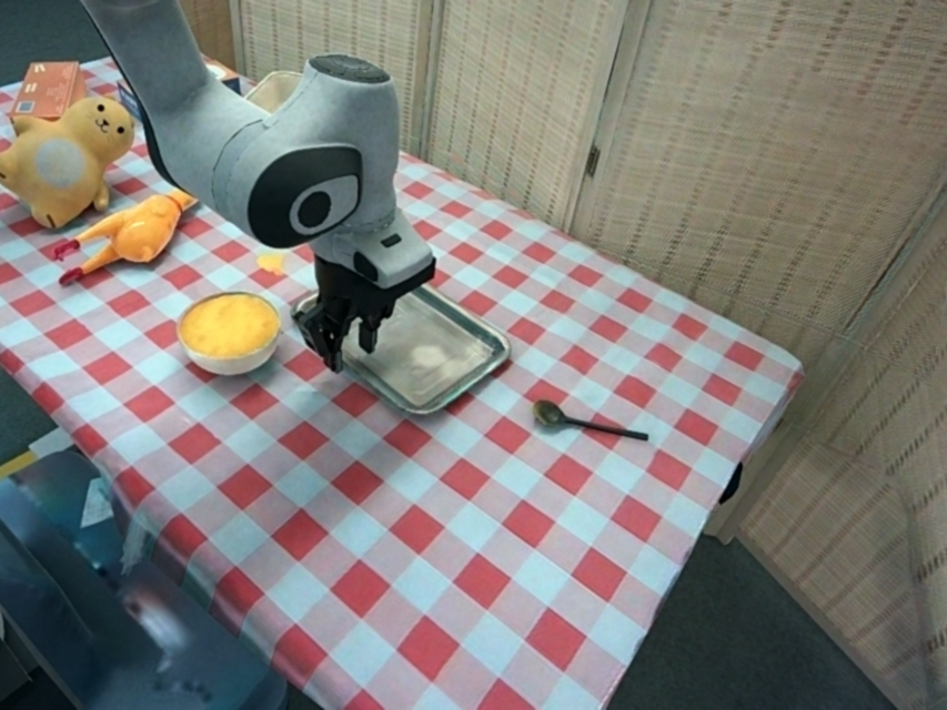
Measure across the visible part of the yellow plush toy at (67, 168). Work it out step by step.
Physical size ≈ 12.5 cm
Edge pixels: (55, 121), (80, 212)
Size in the image = √((80 - 55)² + (212 - 121)²) = 94 px
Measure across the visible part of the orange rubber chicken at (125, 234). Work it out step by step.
Physical size ≈ 6.7 cm
Edge pixels: (115, 213), (138, 261)
Size in the image = √((138 - 115)² + (261 - 213)²) = 53 px
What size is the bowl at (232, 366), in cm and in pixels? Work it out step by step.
Physical size ≈ 11.7 cm
Edge pixels: (176, 332), (280, 332)
Size in the image = 280 - 176 = 104 px
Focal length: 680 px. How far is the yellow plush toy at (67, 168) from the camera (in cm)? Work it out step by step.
Distance = focal length × physical size / size in the image = 680 × 12.5 / 94 = 90.4 cm
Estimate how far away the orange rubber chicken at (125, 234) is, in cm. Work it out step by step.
Distance = focal length × physical size / size in the image = 680 × 6.7 / 53 = 86.0 cm
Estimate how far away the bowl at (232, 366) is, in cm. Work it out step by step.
Distance = focal length × physical size / size in the image = 680 × 11.7 / 104 = 76.5 cm
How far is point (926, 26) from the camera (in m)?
0.819
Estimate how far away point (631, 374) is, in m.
0.841
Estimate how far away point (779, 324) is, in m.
1.145
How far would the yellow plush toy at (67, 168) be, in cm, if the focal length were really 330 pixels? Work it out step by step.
Distance = focal length × physical size / size in the image = 330 × 12.5 / 94 = 43.9 cm
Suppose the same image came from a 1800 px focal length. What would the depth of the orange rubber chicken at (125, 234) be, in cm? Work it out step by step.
Distance = focal length × physical size / size in the image = 1800 × 6.7 / 53 = 227.5 cm
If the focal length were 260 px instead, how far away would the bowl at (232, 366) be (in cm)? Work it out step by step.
Distance = focal length × physical size / size in the image = 260 × 11.7 / 104 = 29.2 cm
